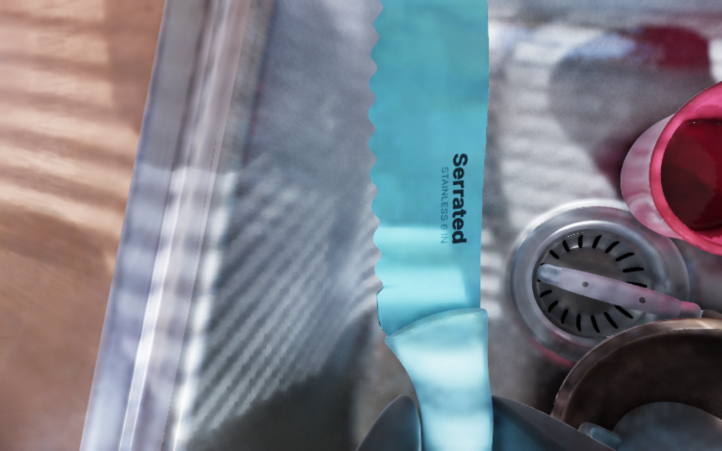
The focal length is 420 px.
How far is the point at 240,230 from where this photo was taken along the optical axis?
0.555 feet

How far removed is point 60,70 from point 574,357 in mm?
349

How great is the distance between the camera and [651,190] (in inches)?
8.69

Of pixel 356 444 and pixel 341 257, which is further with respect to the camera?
pixel 356 444

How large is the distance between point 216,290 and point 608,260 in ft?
0.944

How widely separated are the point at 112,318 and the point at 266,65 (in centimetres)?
11.7

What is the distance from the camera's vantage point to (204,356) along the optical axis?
0.166m

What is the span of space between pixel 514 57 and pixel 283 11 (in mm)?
202

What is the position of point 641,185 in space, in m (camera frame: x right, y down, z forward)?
(0.162, -0.023, 0.243)

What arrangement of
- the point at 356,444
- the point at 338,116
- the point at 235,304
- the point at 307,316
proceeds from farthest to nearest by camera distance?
the point at 356,444 → the point at 307,316 → the point at 338,116 → the point at 235,304

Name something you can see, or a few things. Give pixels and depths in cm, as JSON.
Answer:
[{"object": "utensil", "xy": [619, 289], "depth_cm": 28.8}, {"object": "sink drain strainer", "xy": [524, 303], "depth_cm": 31.0}, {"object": "blue knife", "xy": [445, 283], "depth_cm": 13.6}]

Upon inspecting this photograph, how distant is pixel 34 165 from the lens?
19.3 cm

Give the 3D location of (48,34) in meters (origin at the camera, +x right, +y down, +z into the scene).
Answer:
(-0.144, -0.088, 0.193)

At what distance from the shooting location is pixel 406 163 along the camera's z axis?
0.453 feet

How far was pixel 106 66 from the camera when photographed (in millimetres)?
184

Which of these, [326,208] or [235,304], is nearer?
[235,304]

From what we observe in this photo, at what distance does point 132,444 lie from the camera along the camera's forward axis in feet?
0.552

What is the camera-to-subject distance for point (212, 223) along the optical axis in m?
0.160
